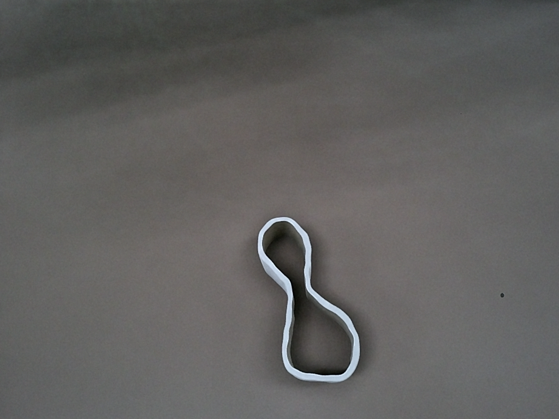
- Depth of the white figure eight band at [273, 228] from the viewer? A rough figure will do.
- 15 centimetres.
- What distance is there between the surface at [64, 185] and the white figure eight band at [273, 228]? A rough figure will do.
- 13 centimetres.
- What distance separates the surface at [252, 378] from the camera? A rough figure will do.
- 13 centimetres.
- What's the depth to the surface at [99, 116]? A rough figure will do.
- 22 centimetres.
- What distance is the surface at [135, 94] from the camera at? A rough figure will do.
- 22 centimetres.
